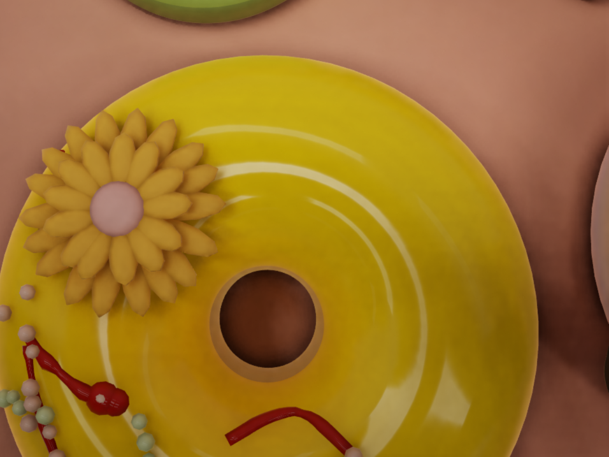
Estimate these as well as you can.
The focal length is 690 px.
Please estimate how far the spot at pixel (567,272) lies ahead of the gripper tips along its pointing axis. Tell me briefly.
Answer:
27 mm in the pointing direction.
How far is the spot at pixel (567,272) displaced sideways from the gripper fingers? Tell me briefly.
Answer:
Looks like 45 mm right.
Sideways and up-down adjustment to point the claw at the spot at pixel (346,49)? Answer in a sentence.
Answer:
12 mm right and 25 mm up should do it.
